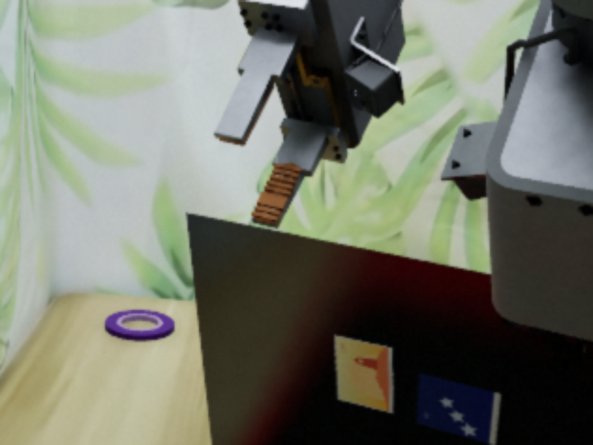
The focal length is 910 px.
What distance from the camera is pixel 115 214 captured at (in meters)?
0.998

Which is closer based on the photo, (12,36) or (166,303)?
(12,36)

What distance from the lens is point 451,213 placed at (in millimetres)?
1008

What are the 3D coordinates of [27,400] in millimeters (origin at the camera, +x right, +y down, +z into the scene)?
(-223, 148, 739)

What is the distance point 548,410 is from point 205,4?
0.636 metres

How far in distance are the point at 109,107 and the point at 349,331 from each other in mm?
581

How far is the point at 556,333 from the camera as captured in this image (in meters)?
0.333

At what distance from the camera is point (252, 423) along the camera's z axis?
20.39 inches

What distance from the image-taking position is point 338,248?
1.424 ft

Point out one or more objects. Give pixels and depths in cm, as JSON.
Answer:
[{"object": "purple ribbon roll", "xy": [124, 333], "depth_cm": 88.0}]

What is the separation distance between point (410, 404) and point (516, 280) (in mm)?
174

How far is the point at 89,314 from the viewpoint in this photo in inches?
36.89

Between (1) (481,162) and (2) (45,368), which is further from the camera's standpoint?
(2) (45,368)

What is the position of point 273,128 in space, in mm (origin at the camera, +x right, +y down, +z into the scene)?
(-26, -100, 982)

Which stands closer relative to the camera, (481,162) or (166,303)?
(481,162)

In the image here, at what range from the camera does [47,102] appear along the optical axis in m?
0.926

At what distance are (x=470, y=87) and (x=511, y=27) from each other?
0.234 feet

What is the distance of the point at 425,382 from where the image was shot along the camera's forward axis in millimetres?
449
